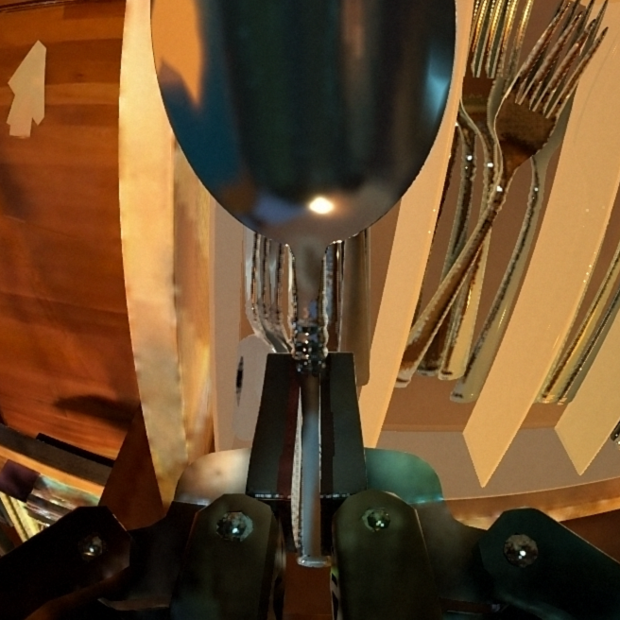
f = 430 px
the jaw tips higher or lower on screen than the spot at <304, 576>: higher
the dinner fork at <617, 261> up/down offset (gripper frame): down by 14mm
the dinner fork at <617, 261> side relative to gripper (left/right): right
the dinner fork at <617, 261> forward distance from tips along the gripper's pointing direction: 88mm
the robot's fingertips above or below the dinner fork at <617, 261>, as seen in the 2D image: below
